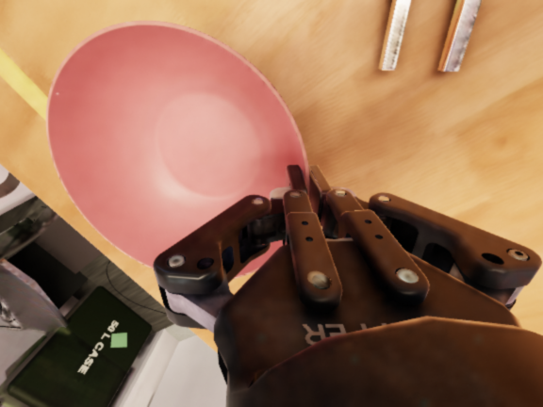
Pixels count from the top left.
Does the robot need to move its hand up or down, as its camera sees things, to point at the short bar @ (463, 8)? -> That's a move up.
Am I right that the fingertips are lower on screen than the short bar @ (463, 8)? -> Yes.
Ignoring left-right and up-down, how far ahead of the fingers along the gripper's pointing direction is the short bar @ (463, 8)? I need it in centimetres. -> 4.1 cm from the fingertips.
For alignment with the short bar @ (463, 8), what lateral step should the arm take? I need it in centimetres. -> Probably 9.6 cm right.
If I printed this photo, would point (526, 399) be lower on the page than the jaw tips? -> Yes.
